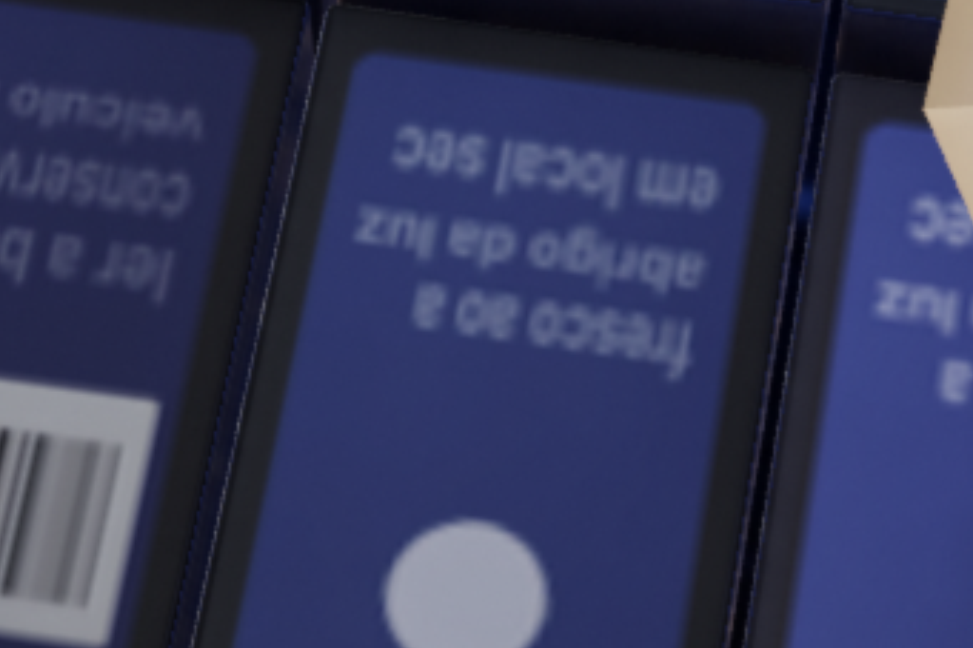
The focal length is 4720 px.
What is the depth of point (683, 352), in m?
0.377
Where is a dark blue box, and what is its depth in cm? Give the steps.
Pixel: (418, 335)
Opposite edges: (248, 377), (758, 457)
Size in the image = sqrt((758 - 248)^2 + (457 - 377)^2) = 516 px
Actual size ≈ 4.1 cm
Depth = focal length * actual size / size in the image = 4720 * 4.1 / 516 = 37.5 cm
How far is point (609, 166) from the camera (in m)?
0.385
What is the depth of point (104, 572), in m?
0.371
